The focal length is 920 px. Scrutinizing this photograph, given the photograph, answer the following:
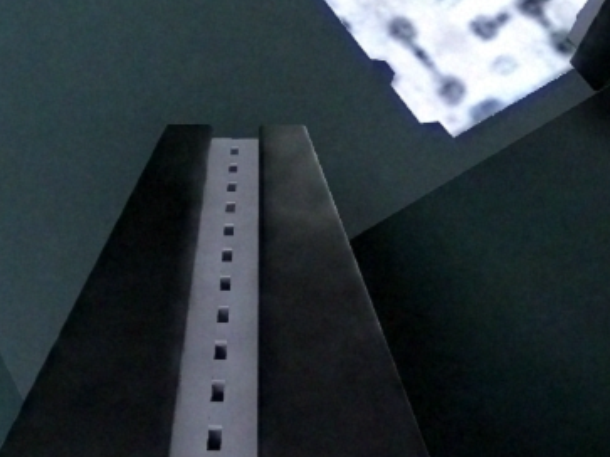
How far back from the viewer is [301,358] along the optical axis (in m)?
0.056

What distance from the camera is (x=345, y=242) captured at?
7.0 centimetres

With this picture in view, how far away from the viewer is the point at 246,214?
0.249 ft

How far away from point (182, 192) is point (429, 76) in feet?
0.184

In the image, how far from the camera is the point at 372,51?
12.4 centimetres

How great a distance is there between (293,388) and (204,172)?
0.106 ft

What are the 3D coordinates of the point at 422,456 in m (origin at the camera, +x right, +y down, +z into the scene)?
(0.006, 0.012, 0.049)

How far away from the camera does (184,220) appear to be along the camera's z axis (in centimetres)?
7.2

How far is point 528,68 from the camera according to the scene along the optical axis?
124 mm

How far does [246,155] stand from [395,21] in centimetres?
4.8

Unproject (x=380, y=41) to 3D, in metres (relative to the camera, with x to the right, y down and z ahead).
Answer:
(0.010, -0.026, 0.125)

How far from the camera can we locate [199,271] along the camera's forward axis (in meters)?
0.067

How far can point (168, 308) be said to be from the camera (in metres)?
0.061

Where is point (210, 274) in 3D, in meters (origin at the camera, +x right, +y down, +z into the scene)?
(-0.007, 0.003, 0.067)

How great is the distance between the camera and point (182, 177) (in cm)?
8.0

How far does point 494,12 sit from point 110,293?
0.084 metres

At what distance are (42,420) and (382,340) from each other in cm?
2.1
